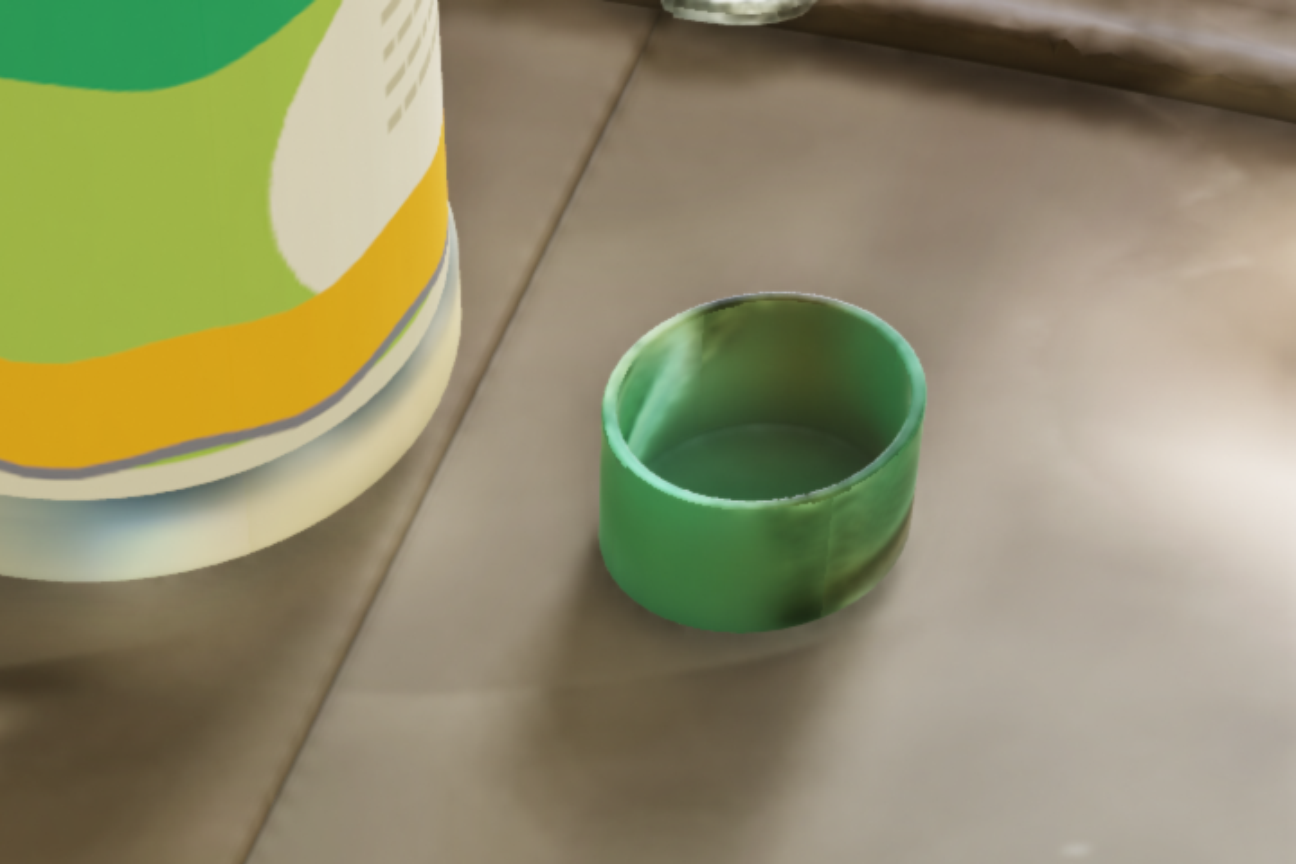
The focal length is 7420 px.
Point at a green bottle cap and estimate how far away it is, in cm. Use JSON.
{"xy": [715, 503], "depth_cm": 97.4}
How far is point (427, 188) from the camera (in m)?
0.986
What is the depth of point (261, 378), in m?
0.973
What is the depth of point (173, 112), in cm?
93.3
